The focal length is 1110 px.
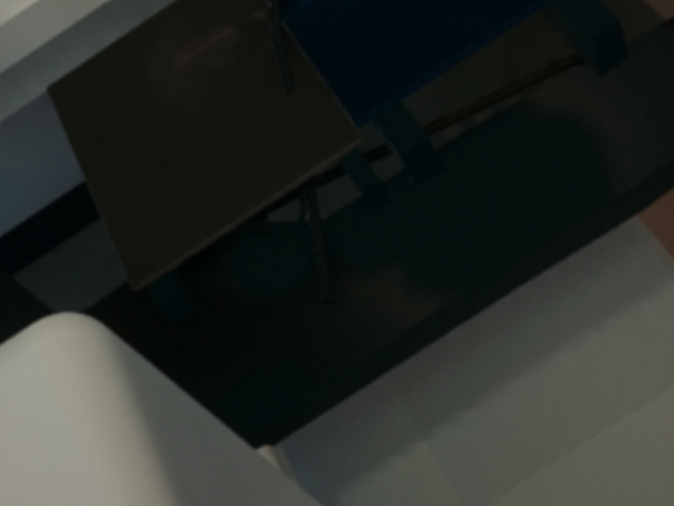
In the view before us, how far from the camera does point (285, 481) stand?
1.208 feet

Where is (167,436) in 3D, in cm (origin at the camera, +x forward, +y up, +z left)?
(27.3, -4.5, 4.2)

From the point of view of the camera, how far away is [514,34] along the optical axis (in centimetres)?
139.5

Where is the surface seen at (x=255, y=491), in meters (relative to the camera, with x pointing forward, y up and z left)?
(0.323, -0.069, 0.024)

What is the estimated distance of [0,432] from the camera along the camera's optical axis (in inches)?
10.27

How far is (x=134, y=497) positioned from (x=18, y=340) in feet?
0.185

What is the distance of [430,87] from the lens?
140.3 cm

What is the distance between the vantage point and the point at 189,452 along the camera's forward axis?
11.14 inches

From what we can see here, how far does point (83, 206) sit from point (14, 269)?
0.439 feet

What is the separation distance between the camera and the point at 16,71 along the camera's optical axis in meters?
0.594

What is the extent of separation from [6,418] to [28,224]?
123.6 cm

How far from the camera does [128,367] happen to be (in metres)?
0.277

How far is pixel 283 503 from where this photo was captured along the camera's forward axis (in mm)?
347

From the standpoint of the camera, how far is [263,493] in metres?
0.331

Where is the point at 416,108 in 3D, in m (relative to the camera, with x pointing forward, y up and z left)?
(1.394, 0.181, -0.100)
